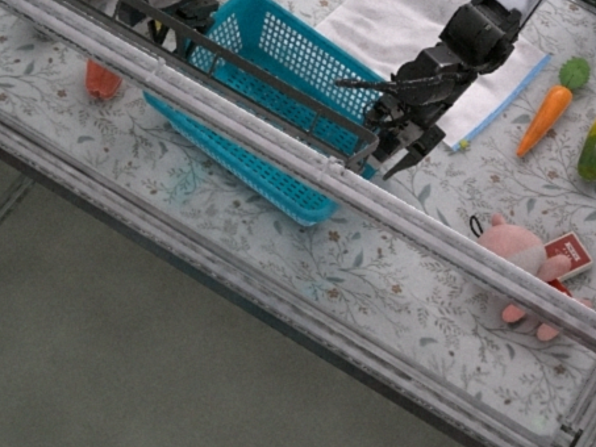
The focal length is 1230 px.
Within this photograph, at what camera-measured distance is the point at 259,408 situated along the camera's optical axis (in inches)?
98.49

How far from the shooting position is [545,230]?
6.114ft

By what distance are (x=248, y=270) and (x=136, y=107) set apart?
1.072ft

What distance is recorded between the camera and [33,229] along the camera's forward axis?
104.81 inches

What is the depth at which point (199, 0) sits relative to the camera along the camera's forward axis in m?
1.783

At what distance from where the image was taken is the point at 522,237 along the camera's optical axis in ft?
5.744

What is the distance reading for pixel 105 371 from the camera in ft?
8.268

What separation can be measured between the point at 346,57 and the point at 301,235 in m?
0.278

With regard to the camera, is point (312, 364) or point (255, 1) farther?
point (312, 364)

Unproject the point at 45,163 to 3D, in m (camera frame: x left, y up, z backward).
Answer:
(0.388, 0.092, -1.884)

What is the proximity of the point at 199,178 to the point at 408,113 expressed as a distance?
0.384 m

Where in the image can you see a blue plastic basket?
(250, 20)

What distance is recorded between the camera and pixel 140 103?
192.9cm

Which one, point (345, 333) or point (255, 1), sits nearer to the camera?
point (345, 333)

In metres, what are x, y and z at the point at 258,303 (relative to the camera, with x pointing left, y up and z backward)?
(0.059, -0.118, -1.815)

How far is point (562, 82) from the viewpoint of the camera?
6.447 ft

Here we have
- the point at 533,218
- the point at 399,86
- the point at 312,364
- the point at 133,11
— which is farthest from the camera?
the point at 312,364

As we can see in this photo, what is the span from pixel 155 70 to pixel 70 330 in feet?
4.004
